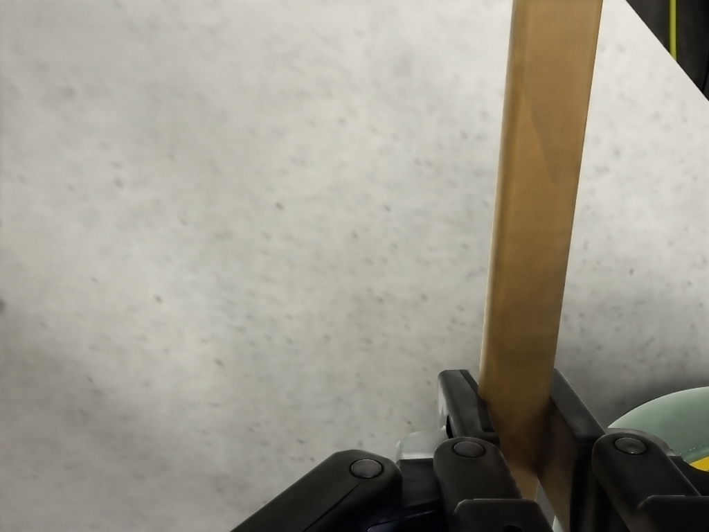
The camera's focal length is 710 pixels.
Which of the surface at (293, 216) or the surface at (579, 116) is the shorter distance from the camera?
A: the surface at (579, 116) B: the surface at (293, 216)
A
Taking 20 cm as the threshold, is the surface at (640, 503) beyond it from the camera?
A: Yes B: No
B
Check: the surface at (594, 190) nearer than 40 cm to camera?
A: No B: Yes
B
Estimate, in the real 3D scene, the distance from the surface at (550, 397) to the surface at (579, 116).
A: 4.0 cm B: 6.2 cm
B
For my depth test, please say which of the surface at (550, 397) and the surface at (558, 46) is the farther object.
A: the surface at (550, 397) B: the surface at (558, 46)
A
